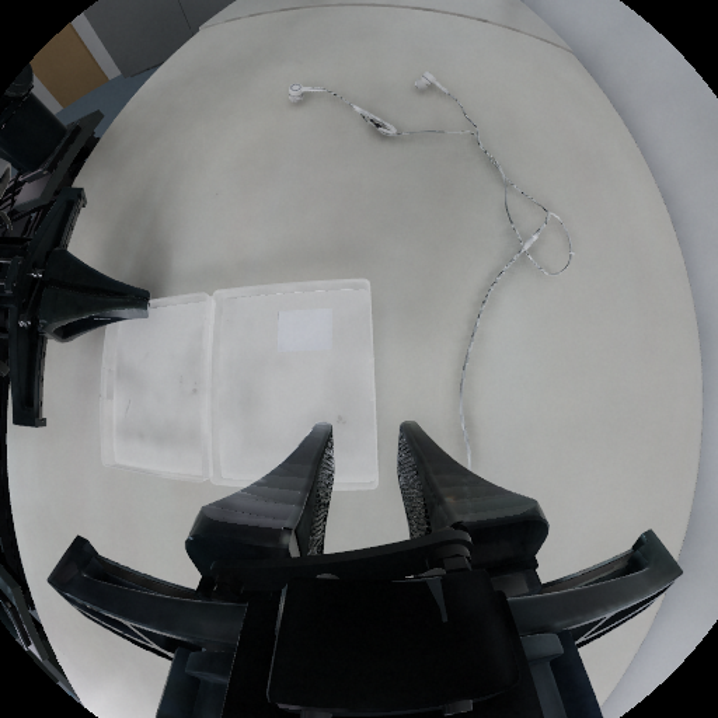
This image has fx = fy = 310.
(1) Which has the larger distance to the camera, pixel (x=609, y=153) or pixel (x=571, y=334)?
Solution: pixel (x=609, y=153)
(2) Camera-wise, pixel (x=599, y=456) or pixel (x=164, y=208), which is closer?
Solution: pixel (x=599, y=456)
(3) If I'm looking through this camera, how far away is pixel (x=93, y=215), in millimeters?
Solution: roughly 194 millimetres
